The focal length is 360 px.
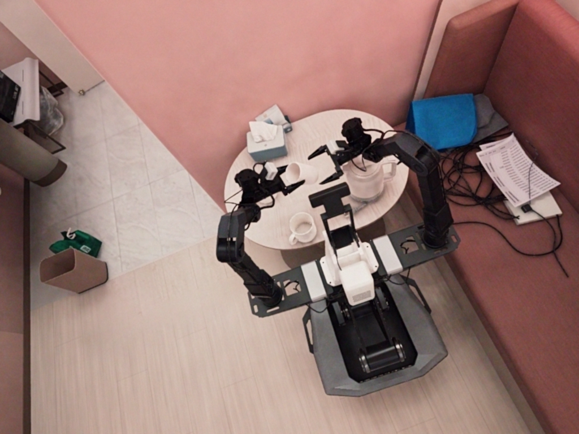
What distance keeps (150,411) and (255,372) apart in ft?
2.083

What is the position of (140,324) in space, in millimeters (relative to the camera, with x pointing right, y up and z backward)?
(-927, -667, -2267)

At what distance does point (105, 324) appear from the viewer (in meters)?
2.315

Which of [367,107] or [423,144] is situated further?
[367,107]

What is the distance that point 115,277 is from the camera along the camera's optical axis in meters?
2.439

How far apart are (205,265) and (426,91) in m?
1.620

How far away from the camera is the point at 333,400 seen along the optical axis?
6.146ft

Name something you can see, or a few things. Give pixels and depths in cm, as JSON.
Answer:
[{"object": "blue cloth bag", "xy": [442, 125], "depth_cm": 175.1}, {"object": "waste bin", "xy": [82, 265], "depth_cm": 224.1}, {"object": "white flat box", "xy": [541, 202], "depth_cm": 158.7}, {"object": "white papers", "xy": [515, 181], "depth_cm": 160.0}, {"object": "tissue box", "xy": [277, 151], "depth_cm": 156.6}, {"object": "cup", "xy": [296, 175], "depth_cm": 129.3}]

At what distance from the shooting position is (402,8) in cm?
136.6

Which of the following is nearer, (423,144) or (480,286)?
(423,144)

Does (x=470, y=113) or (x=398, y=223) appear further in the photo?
(x=398, y=223)

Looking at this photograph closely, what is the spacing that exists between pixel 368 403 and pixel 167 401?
1.112 metres

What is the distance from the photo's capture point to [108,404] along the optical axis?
2107mm

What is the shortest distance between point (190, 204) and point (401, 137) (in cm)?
183.5

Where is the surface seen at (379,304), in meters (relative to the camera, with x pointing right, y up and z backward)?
(0.456, -0.441, -1.840)

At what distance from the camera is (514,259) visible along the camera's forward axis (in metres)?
1.543

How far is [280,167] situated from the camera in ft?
4.151

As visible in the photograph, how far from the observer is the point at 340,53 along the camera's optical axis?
4.763ft
